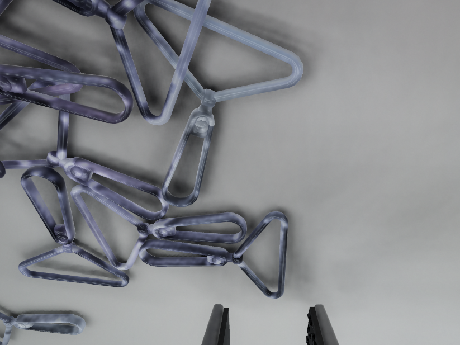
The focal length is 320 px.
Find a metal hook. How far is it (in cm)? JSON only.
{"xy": [236, 258], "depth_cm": 13.7}
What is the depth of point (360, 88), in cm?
9.7
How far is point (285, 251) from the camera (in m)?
0.134
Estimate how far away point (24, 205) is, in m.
0.132
